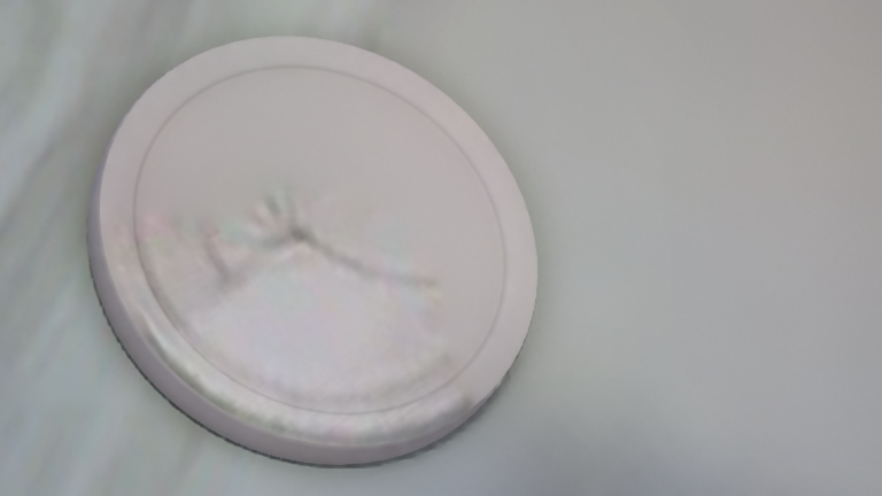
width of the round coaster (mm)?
79 mm

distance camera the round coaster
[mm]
492 mm

